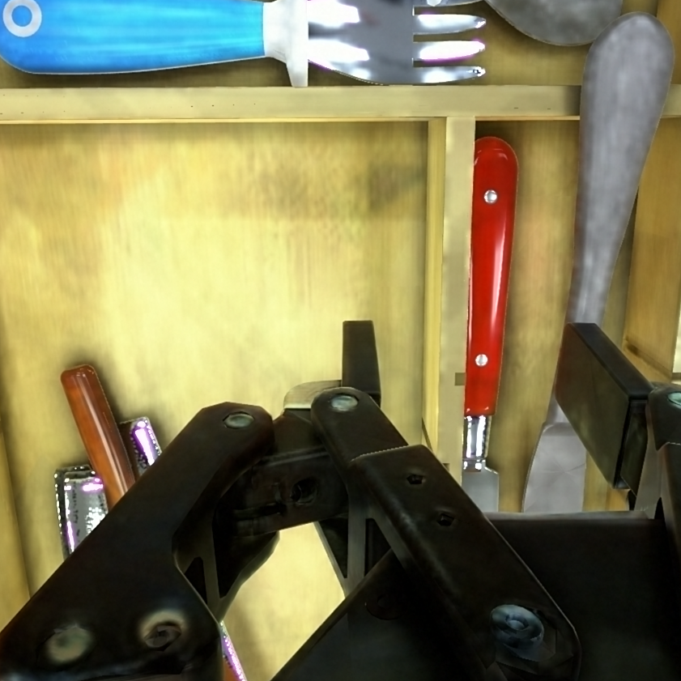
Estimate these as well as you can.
Measured from the camera, the blue handled utensil at (363, 34) is 0.19 m away.
The surface at (534, 56) sits 0.20 m from the camera.
As the crow flies, the table knife at (615, 142) to the surface at (534, 56) is 0.05 m.
The distance between the lens and the surface at (78, 297) is 0.22 m.
distance from the surface at (193, 534) to the blue handled utensil at (363, 34) is roughly 0.15 m
The camera's distance to the table knife at (615, 142) comes out to 0.17 m.
In camera coordinates, the surface at (308, 477) has a depth of 0.12 m.
